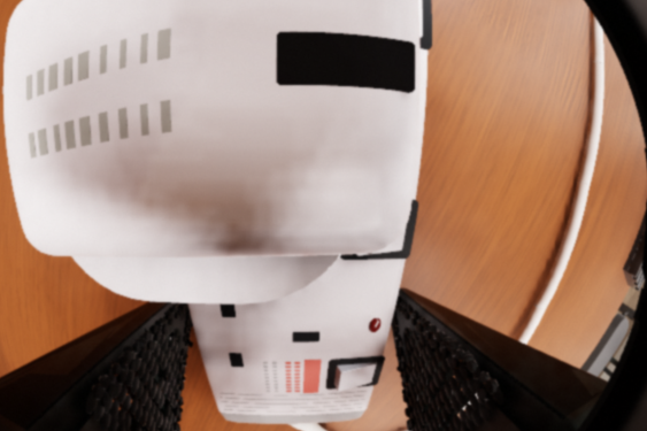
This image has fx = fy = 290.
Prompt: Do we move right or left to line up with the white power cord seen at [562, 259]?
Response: Right.

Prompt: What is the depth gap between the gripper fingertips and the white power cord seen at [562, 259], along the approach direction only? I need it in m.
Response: It's 0.015 meters.

